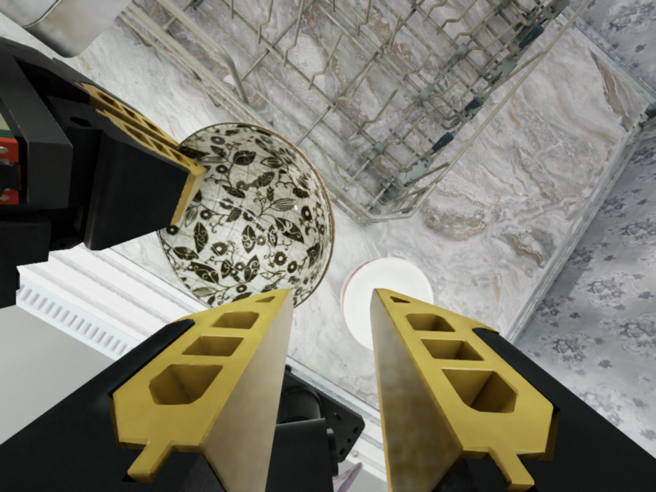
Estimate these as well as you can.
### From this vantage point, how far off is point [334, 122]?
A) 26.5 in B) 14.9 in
B

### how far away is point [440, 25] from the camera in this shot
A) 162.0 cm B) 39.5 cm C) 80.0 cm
B

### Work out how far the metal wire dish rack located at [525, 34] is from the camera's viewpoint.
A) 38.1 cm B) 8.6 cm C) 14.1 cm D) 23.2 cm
A

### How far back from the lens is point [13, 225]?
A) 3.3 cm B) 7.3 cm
B

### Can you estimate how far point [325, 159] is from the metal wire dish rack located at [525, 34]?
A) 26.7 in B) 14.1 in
B

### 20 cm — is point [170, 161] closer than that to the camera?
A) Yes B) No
A

